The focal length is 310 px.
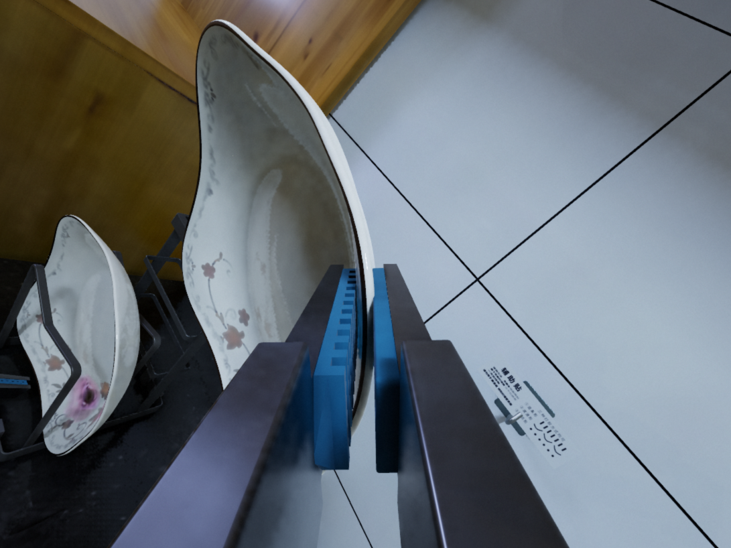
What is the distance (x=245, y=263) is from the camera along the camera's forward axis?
215 mm

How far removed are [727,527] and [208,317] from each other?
1.403 ft

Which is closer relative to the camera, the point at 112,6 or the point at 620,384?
the point at 620,384

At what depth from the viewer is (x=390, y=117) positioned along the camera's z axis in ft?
1.470

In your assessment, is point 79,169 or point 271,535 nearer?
point 271,535

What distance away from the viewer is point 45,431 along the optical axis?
29.9 cm

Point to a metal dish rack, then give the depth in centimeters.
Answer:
[153, 266], 37.2 centimeters

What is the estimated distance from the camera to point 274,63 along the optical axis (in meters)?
0.106

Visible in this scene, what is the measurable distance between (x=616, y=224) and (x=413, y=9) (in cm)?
38.8

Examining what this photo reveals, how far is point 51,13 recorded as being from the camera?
0.281m

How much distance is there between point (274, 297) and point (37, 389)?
0.349 meters

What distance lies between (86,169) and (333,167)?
0.450 meters

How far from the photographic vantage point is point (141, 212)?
452mm

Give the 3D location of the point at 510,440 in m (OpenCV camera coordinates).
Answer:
(0.150, 0.172, 0.312)

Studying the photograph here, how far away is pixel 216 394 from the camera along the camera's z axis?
46.9 centimetres

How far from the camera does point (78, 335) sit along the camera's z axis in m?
0.335

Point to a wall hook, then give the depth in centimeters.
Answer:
(521,406), 31.1 centimeters

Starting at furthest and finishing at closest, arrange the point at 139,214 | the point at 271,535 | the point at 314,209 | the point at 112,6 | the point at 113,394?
the point at 139,214, the point at 112,6, the point at 113,394, the point at 314,209, the point at 271,535

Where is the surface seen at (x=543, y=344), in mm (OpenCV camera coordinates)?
(181, 72, 312)
